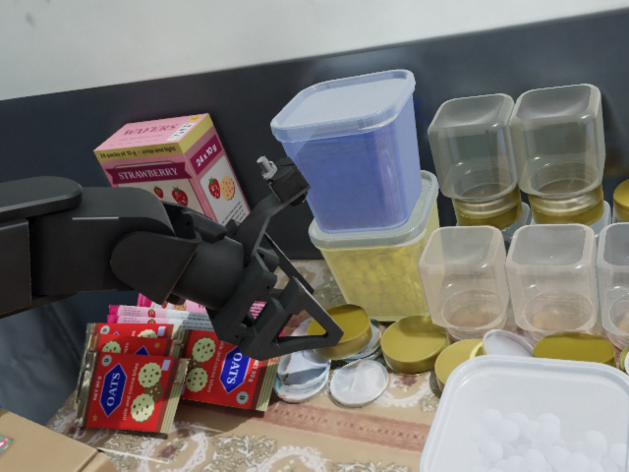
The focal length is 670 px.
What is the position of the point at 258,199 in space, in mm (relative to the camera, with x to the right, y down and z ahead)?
(-60, -40, 729)

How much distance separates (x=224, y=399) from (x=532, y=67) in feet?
1.232

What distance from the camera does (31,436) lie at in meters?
0.509

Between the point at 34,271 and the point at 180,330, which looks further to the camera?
the point at 180,330

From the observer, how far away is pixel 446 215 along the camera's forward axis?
0.649m

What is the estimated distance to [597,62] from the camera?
0.512m

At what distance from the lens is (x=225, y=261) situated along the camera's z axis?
1.661 ft

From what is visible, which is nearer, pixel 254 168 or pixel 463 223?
pixel 463 223

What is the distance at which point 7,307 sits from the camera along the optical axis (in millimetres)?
436

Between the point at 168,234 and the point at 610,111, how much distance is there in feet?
1.162

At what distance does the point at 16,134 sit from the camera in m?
0.815

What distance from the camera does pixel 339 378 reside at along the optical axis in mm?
579

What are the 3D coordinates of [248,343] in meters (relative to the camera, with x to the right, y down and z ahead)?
(-0.050, 0.080, 0.504)

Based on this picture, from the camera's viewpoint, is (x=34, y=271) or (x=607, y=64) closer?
(x=34, y=271)

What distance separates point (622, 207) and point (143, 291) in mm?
366

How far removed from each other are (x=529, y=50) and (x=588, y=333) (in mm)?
222

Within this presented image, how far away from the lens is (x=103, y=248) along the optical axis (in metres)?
0.462

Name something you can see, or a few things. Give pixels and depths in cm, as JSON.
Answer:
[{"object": "red snack packet", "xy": [129, 386], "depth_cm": 61.6}]
